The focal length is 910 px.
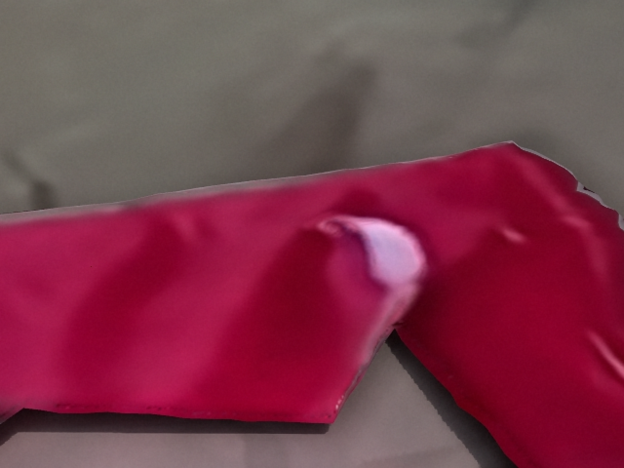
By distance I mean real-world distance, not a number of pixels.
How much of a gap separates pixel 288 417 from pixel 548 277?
5.4cm

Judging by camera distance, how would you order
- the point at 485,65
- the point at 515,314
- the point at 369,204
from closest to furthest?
the point at 515,314 < the point at 369,204 < the point at 485,65

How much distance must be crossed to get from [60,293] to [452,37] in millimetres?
106

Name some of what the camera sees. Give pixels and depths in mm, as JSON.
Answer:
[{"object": "red fabric offcut", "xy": [113, 334], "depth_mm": 177}]

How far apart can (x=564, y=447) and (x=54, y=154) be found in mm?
131

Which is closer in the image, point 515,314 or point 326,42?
point 515,314

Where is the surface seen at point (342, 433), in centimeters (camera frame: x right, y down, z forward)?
(0.6, 3.6, 16.4)

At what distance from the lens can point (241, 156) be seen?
0.20 metres

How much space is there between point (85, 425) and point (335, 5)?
11.7 cm

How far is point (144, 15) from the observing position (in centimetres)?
23.3

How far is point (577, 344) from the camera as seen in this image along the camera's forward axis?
6.27 inches

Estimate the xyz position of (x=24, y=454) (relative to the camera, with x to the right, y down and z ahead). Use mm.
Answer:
(-54, 42, 171)

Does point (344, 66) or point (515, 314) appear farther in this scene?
point (344, 66)

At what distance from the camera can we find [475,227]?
177 mm

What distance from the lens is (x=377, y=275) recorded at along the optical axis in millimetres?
175

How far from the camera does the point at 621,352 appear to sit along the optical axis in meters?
0.16

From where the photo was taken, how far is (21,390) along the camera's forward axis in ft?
0.55

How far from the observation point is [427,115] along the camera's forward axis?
0.20 metres
